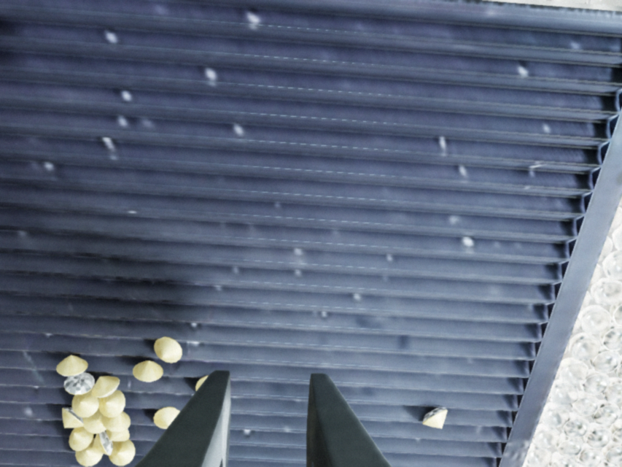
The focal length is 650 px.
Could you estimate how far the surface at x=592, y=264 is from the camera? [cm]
Roughly 13.0 centimetres from the viewpoint.

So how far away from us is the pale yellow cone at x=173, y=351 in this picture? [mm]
134 millimetres or so.

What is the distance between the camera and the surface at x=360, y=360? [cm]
Looks like 14.1 centimetres.

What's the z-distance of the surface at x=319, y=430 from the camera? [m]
0.092 metres from the camera.

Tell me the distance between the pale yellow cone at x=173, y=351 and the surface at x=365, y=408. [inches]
Approximately 1.8 inches.

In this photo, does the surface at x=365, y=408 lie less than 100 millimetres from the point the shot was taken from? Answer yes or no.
No.

